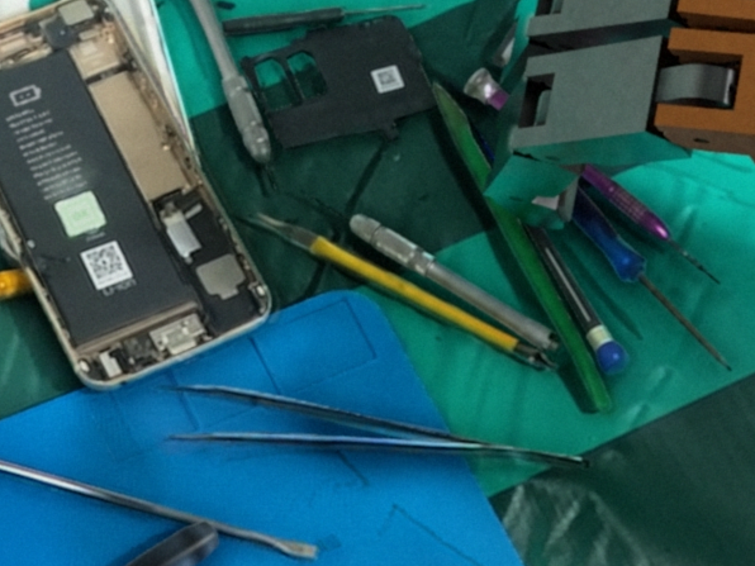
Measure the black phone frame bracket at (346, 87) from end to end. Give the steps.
Actual size ≈ 6.4 cm
Endpoints: (267, 120), (421, 56)
Size in the image = √((421 − 267)² + (120 − 56)²) = 167 px
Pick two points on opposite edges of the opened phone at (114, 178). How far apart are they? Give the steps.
Actual size ≈ 7.4 cm
Endpoints: (5, 233), (186, 142)
Size in the image = √((186 − 5)² + (233 − 142)²) = 203 px
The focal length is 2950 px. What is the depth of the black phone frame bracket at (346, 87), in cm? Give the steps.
Distance = focal length × actual size ÷ size in the image = 2950 × 6.4 ÷ 167 = 113.1 cm
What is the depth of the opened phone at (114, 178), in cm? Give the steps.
Distance = focal length × actual size ÷ size in the image = 2950 × 7.4 ÷ 203 = 107.5 cm
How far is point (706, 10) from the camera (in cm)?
89.5
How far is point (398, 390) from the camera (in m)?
1.01
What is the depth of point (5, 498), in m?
0.99
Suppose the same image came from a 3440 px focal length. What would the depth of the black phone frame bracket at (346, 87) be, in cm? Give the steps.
Distance = focal length × actual size ÷ size in the image = 3440 × 6.4 ÷ 167 = 131.8 cm
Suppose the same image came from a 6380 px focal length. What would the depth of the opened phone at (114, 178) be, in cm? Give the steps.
Distance = focal length × actual size ÷ size in the image = 6380 × 7.4 ÷ 203 = 232.6 cm
